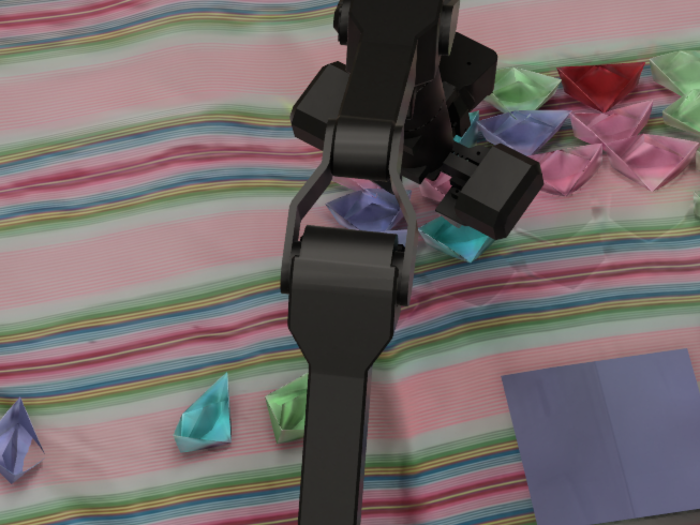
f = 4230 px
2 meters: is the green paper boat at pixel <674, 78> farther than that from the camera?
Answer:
yes
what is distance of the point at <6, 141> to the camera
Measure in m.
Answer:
3.24
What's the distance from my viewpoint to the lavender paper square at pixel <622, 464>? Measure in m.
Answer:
3.05
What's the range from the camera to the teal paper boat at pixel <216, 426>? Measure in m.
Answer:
3.06
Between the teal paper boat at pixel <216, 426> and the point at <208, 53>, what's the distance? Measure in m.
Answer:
0.38
